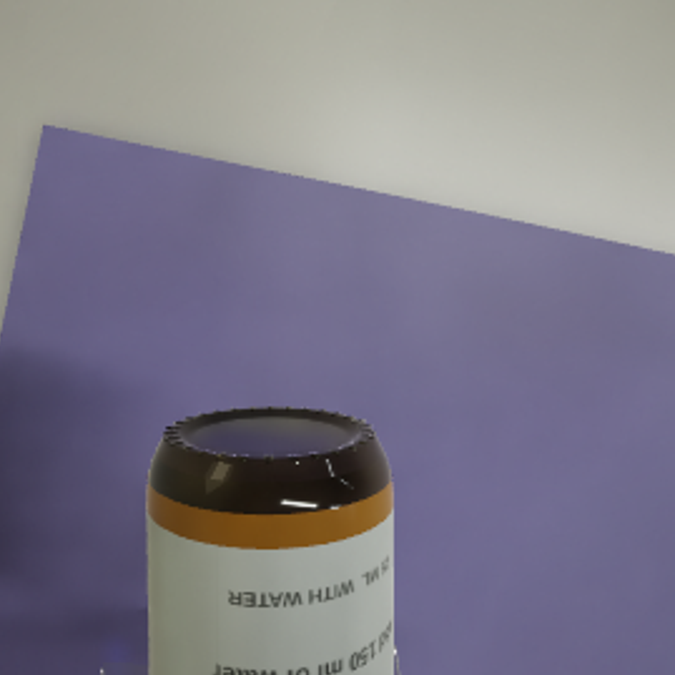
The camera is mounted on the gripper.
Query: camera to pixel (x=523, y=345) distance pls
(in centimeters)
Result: Roughly 23.7 cm.
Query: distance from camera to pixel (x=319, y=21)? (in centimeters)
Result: Its depth is about 21.9 cm.
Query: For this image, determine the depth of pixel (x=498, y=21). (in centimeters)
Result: 22.6 cm from the camera.
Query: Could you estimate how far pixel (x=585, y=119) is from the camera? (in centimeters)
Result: Its depth is about 23.3 cm.
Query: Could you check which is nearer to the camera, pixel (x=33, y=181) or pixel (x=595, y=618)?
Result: Pixel (x=33, y=181) is nearer.
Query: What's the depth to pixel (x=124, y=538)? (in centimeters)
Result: Looks like 22.9 cm.
